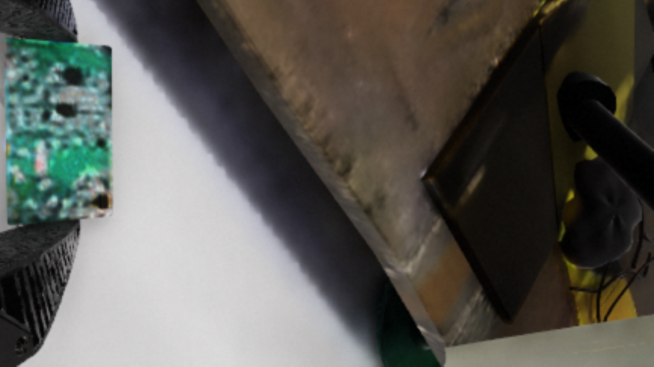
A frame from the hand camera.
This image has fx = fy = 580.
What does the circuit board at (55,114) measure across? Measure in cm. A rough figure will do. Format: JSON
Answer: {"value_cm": 3}
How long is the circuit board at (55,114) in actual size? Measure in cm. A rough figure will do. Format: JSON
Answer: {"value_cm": 6}
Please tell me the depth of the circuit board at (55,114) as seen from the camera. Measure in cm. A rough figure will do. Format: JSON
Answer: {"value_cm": 19}
